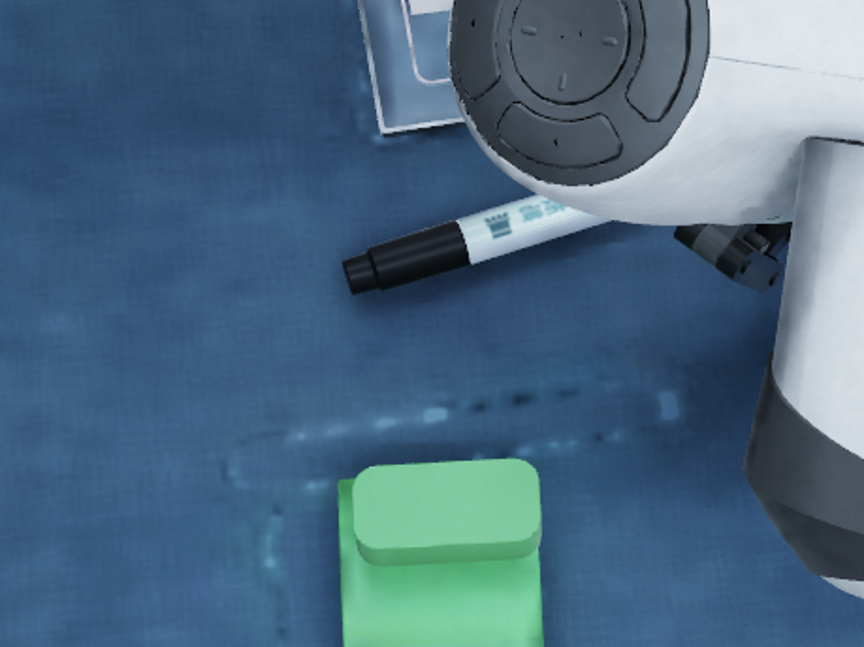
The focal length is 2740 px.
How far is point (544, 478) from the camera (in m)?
0.94
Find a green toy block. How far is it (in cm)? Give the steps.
Location: (462, 546)
Edge pixels: (340, 583), (540, 572)
Span in pixels = √((540 − 340)² + (583 − 572)²) = 200 px
Real span ≈ 6.4 cm
Distance = focal length × real span ÷ span in pixels = 2740 × 6.4 ÷ 200 = 87.7 cm
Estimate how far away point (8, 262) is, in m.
0.95
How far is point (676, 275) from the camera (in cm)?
96.7
